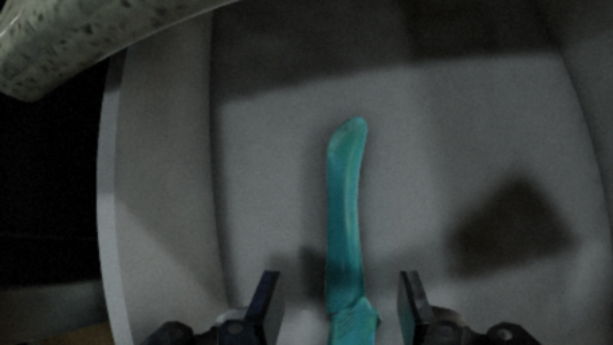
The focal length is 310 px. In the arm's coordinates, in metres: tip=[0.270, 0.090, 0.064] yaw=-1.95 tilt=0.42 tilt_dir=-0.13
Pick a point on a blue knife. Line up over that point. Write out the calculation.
Blue knife: pixel (350, 336)
Going straight down, the gripper lands at: (345, 279)
Error right in the image ≈ 0.003 m
Error up in the image ≈ -0.032 m
Image right, in the arm's axes = (cos(yaw), sin(yaw)) = (cos(-1.95), sin(-1.95)) = (-0.370, -0.929)
Image up, in the arm's axes = (-sin(yaw), cos(yaw)) = (0.929, -0.370)
Move = error right * image right + error up * image up = 0.003 * (-0.370, -0.929) + (-0.032) * (0.929, -0.370) = (-0.031, 0.009) m
Goal = tip + move = (0.270, 0.090) + (-0.031, 0.009) = (0.239, 0.099) m
Length of the move = sqrt((-0.031)^2 + 0.009^2) = 0.032 m
Lined up to begin with (within 0.02 m)? 0.032 >= 0.02, so no
